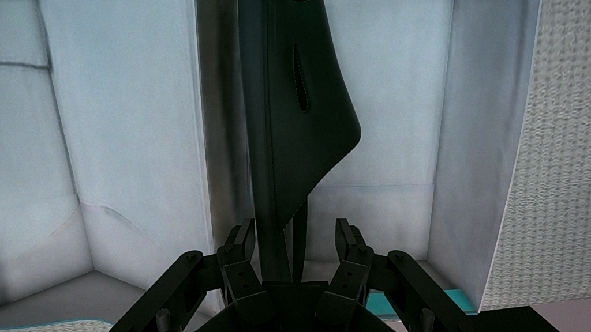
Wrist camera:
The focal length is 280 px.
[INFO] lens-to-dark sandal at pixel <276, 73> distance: 17.6 cm
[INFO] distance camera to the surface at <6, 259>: 26.5 cm
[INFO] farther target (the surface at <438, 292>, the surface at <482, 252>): The surface at <482, 252>
